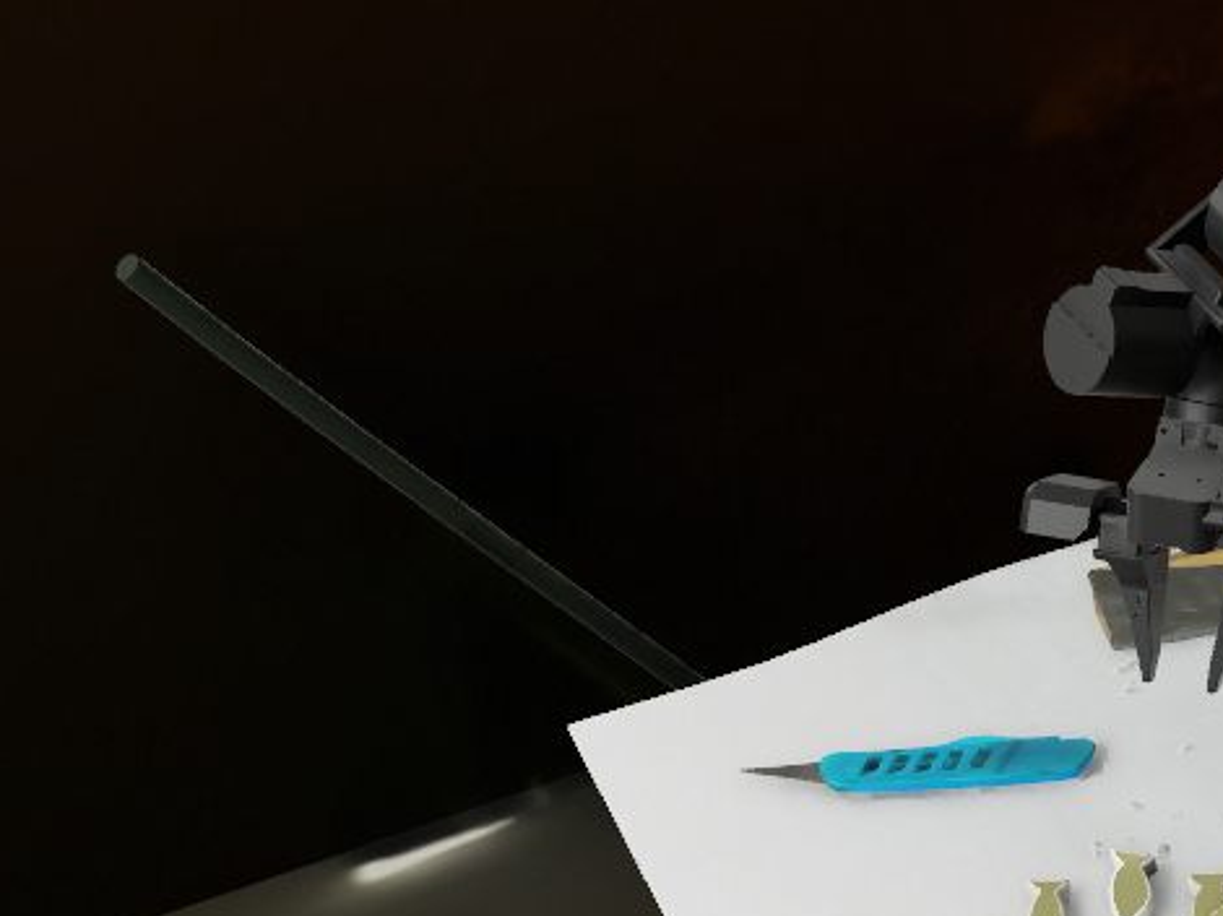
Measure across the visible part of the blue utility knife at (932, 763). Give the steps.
Real size ~ 19.0 cm
Edges: (754, 773), (1095, 755)
Apparent size = sqrt((1095 - 754)**2 + (773 - 755)**2) = 341 px
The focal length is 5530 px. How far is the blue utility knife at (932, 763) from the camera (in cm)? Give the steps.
Distance from the camera = focal length * real size / apparent size = 5530 * 19.0 / 341 = 308.1 cm
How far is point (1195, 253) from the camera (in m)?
2.905
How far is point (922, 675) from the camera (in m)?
3.157
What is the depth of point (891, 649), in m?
3.175
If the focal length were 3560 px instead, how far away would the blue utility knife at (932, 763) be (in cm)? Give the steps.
Distance from the camera = focal length * real size / apparent size = 3560 * 19.0 / 341 = 198.4 cm
